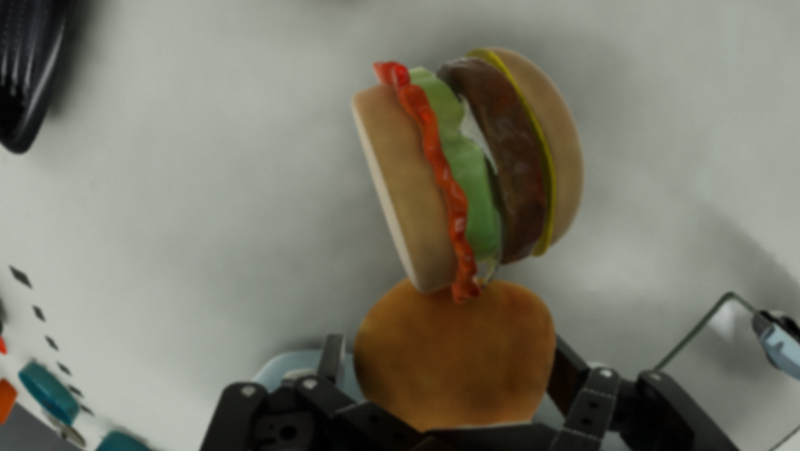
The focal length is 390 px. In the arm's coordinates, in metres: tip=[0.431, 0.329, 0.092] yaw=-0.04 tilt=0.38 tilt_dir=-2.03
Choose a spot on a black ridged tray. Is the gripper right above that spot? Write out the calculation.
Black ridged tray: at (8, 38)
Where the gripper would land: (442, 306)
Gap right in the picture ≈ -0.280 m
Gap up in the picture ≈ 0.168 m
Picture right, in the arm's axes = (cos(yaw), sin(yaw)) = (cos(-0.04), sin(-0.04)) = (0.999, -0.040)
Picture up, in the arm's axes = (-sin(yaw), cos(yaw)) = (0.040, 0.999)
Move = gap right * picture right + gap up * picture up = -0.280 * (0.999, -0.040) + 0.168 * (0.040, 0.999) = (-0.273, 0.179) m
Target = tip + move = (0.431, 0.329) + (-0.273, 0.179) = (0.158, 0.508) m
Distance to move = sqrt((-0.273)^2 + 0.179^2) = 0.326 m
Lined up (within 0.02 m)? 0.326 >= 0.02, so no
